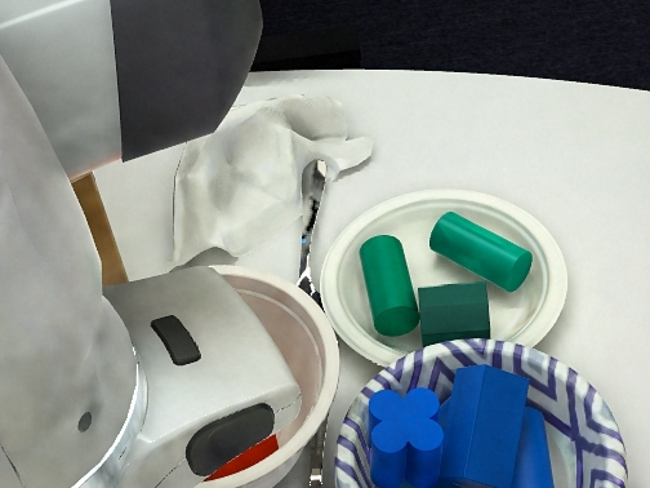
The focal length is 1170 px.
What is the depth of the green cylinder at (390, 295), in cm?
74.6
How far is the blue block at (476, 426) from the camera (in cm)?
62.4
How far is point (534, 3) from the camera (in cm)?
218.0
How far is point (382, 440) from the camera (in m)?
0.582
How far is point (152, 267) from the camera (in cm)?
78.3
